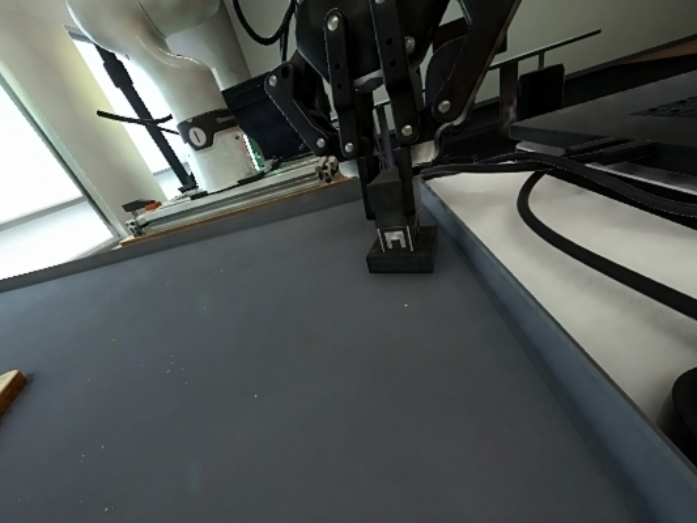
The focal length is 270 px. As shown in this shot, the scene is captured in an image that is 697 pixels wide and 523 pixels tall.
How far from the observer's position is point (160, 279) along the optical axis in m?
0.289

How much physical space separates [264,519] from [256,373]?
0.202 feet

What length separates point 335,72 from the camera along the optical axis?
0.459ft

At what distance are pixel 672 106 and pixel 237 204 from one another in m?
0.610

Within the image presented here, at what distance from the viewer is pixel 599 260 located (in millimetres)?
127

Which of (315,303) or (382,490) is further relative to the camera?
(315,303)

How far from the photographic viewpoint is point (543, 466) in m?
0.081

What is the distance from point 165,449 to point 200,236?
32.3 cm

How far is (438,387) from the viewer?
10.8cm

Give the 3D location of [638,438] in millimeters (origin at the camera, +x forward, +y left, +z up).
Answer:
(68, -67, -41)

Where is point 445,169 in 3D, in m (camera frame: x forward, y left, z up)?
(0.249, -0.085, 0.083)

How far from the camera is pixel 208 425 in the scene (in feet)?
0.381

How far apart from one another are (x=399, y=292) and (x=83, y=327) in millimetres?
292

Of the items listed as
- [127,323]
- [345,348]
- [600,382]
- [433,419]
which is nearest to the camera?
[600,382]

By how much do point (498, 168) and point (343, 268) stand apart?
0.137 metres

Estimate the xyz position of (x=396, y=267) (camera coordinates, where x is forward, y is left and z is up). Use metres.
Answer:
(0.177, -0.030, -0.004)

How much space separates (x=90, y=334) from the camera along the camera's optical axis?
0.219 m

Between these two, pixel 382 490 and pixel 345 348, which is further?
pixel 345 348

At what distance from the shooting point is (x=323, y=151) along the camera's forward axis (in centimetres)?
16.1

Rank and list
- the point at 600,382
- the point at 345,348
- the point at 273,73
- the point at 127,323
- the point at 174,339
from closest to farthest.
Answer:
the point at 600,382, the point at 345,348, the point at 273,73, the point at 174,339, the point at 127,323

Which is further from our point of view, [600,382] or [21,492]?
[21,492]

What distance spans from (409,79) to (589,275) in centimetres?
13.1

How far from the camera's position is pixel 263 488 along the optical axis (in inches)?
3.57
